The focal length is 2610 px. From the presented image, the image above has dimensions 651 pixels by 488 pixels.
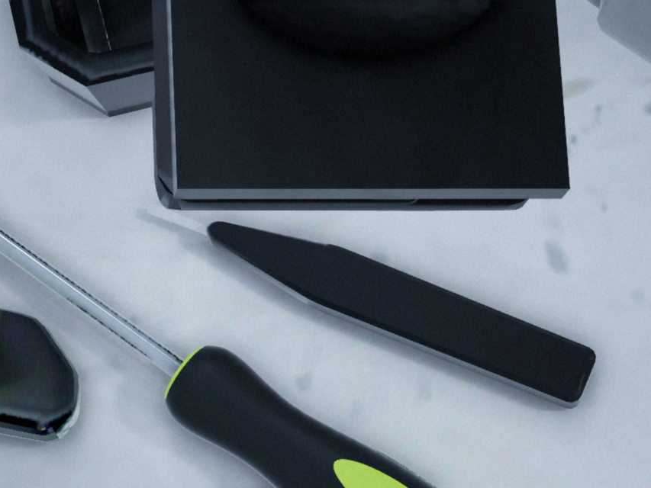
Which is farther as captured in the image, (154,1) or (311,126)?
(154,1)

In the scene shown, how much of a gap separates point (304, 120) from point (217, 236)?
282mm

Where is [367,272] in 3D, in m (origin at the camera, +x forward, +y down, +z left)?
(0.701, 0.008, -0.011)

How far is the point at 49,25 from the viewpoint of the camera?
0.71 meters

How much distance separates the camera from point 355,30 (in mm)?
418

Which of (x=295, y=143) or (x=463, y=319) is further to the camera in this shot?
(x=463, y=319)

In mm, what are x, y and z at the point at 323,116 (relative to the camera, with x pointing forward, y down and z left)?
(426, -21, 0)

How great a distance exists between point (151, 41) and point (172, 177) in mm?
262

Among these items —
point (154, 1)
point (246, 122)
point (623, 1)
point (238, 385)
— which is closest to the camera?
point (623, 1)

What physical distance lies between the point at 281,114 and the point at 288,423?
26.4 centimetres

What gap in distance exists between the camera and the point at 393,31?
41.9 cm

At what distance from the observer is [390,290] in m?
0.70

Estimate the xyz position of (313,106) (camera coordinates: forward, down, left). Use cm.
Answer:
(42.7, -2.2, 0.2)

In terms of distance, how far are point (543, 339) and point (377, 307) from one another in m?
0.04

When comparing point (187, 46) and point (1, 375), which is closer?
point (187, 46)

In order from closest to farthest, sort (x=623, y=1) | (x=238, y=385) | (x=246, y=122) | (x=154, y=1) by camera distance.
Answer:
(x=623, y=1), (x=246, y=122), (x=154, y=1), (x=238, y=385)

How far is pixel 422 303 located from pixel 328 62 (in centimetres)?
27.4

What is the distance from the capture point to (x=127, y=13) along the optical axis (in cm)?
73.1

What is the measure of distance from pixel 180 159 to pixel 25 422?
0.28 m

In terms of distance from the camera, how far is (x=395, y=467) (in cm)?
67.6

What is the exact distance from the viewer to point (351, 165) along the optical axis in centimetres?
42.5

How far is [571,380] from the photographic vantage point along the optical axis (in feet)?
2.26

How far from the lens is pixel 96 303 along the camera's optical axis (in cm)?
70.1
